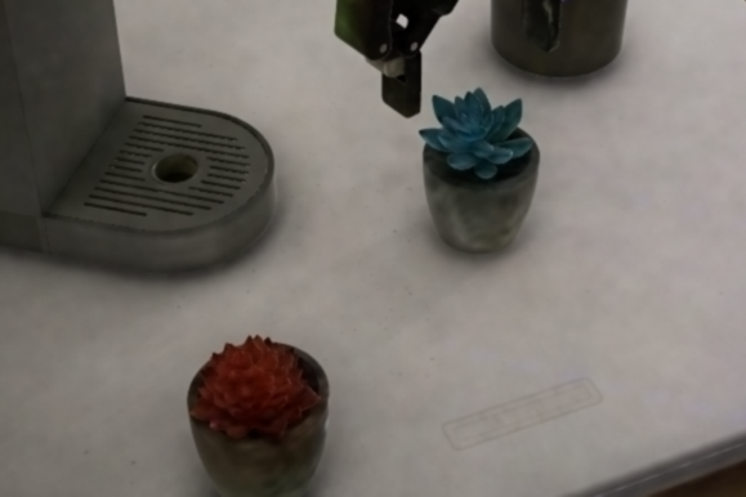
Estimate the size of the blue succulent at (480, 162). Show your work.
Physical size: about 8.8 cm
Edge pixels: (474, 90), (489, 253)
Apparent size = sqrt((489 - 474)^2 + (253 - 90)^2) = 164 px
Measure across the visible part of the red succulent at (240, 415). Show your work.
Physical size: about 6.0 cm
Edge pixels: (188, 415), (329, 415)
Apparent size = 329 - 188 = 141 px
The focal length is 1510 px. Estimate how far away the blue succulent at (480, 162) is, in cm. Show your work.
Depth = focal length * physical size / apparent size = 1510 * 8.8 / 164 = 81.0 cm
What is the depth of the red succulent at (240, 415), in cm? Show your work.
Depth = focal length * physical size / apparent size = 1510 * 6.0 / 141 = 64.3 cm
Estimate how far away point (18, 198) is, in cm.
77.0
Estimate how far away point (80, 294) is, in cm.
77.1
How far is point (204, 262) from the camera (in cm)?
78.2
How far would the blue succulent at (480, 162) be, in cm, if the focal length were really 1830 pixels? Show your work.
Depth = focal length * physical size / apparent size = 1830 * 8.8 / 164 = 98.2 cm
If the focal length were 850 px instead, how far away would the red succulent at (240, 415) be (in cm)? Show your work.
Depth = focal length * physical size / apparent size = 850 * 6.0 / 141 = 36.2 cm
